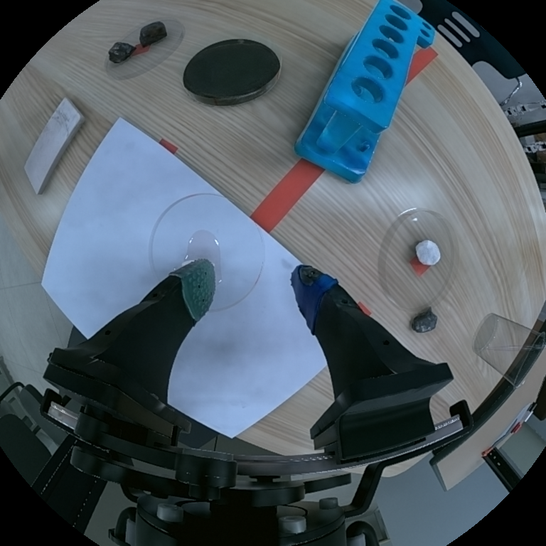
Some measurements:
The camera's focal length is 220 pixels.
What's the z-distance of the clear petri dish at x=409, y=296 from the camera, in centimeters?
The clear petri dish at x=409, y=296 sits about 18.2 centimeters away.
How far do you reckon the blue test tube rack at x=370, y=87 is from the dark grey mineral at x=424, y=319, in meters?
0.200 meters
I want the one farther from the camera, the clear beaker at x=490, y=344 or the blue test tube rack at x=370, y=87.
The clear beaker is further away.
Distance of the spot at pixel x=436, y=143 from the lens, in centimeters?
Its depth is about 15.4 centimeters.
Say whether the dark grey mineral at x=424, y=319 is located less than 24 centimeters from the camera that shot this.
yep
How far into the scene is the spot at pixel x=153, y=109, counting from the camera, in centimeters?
Looks like 13.8 centimeters.
